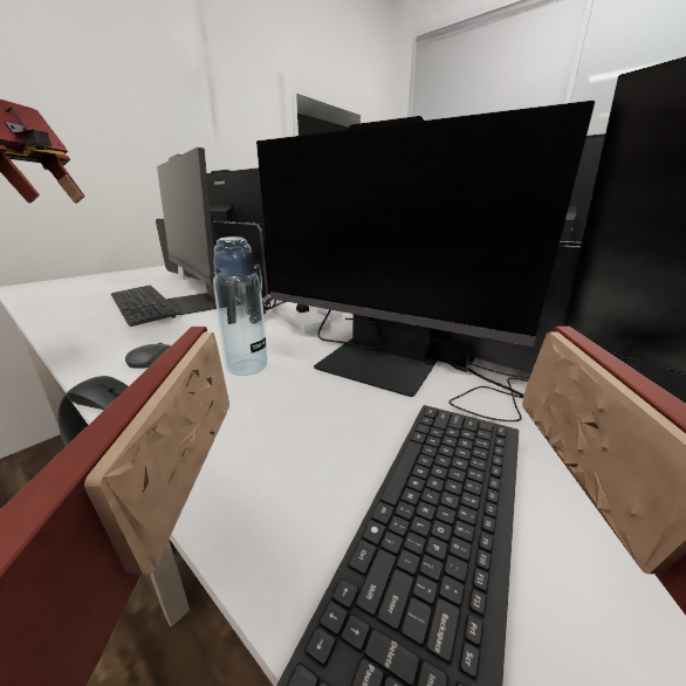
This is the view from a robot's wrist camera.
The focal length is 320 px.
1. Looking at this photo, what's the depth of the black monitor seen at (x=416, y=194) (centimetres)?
Somewhere near 50.7 centimeters.
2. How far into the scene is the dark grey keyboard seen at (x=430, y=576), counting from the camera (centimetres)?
Estimated at 28.5 centimeters.
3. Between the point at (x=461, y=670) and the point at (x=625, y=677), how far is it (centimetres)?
Around 12.4 centimeters.
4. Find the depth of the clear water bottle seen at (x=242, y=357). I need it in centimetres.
Maybe 61.4 centimeters.
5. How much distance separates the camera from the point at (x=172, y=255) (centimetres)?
117.1 centimeters or so.
